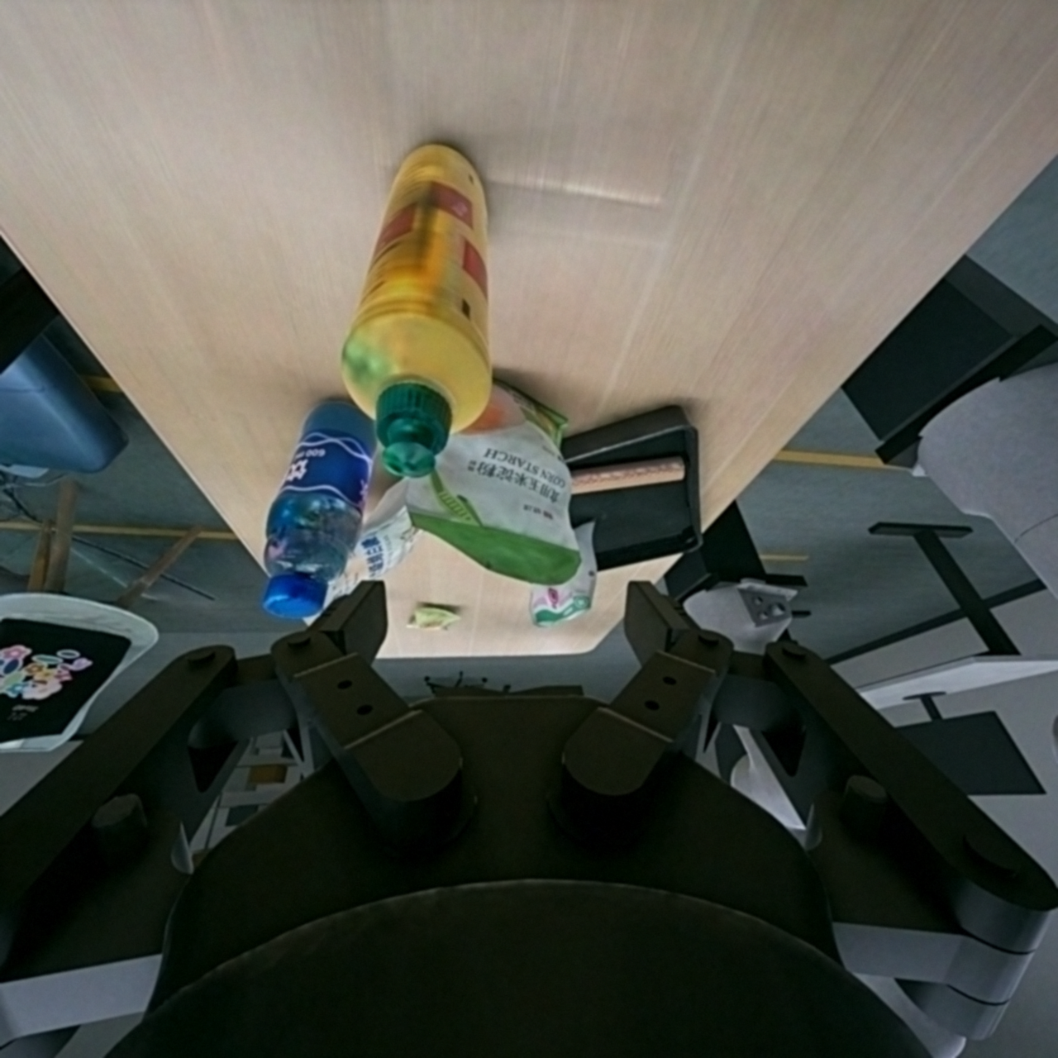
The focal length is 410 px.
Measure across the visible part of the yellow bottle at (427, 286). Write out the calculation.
Physical span ≈ 5.3 cm
Opposite edges: (367, 275), (488, 297)
Apparent span = sqrt((488 - 367)^2 + (297 - 275)^2) = 123 px
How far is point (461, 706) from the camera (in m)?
0.081
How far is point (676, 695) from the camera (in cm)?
7.6
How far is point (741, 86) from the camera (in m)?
0.239
